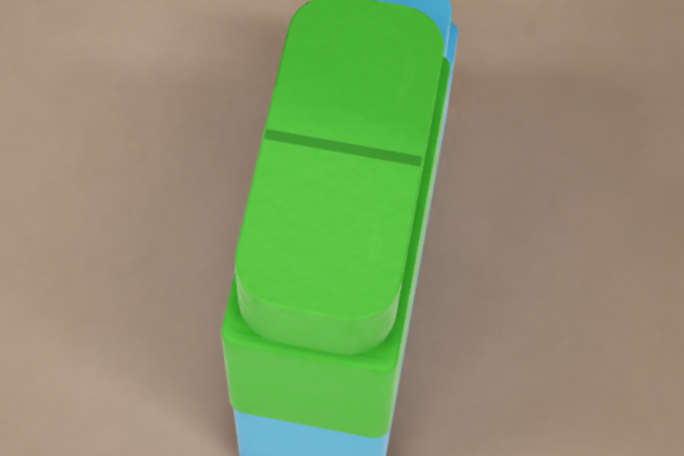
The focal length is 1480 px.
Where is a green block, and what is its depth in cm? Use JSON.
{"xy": [334, 228], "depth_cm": 23.5}
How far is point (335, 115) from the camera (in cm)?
24.4
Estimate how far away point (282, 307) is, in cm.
23.0
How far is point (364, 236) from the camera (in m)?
0.235
